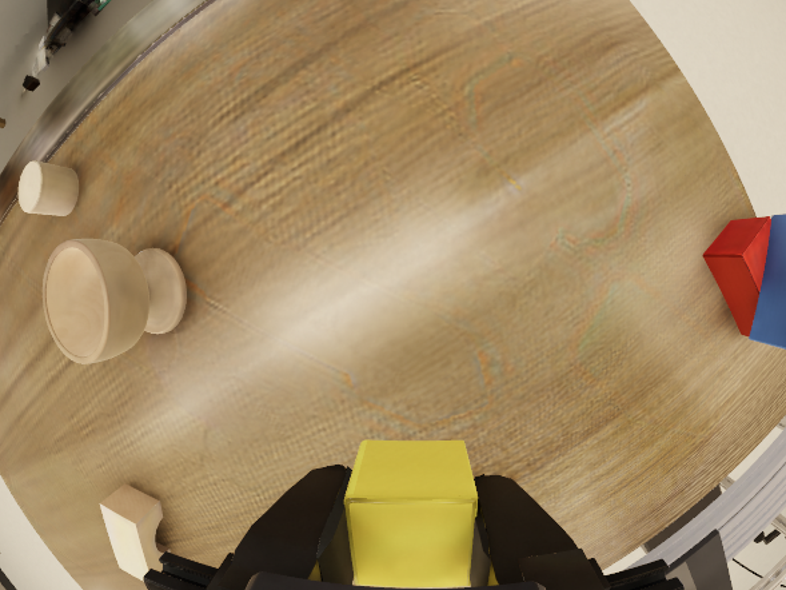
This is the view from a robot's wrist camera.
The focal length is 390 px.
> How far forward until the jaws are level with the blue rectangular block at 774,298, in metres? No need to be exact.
0.03 m.
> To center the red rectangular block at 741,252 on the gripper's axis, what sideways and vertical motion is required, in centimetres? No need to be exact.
15 cm right / 7 cm up.
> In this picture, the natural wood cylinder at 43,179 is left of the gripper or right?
Left.
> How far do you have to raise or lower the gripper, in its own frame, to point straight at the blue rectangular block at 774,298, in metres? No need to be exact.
0.05 m up.
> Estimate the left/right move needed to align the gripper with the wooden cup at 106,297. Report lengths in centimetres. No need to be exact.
11 cm left.
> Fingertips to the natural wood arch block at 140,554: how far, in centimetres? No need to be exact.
20 cm.
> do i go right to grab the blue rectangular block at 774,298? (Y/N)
Y.
